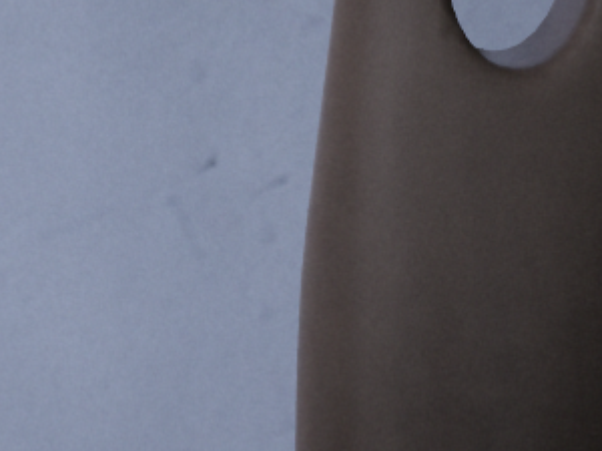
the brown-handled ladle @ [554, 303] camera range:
86mm
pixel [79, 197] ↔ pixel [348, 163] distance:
135mm
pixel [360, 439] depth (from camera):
89mm
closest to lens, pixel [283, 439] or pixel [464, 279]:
Pixel [464, 279]
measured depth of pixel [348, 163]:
88mm
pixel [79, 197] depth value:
218mm
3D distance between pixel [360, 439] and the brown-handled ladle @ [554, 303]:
14mm
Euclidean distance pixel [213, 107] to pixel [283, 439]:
52mm
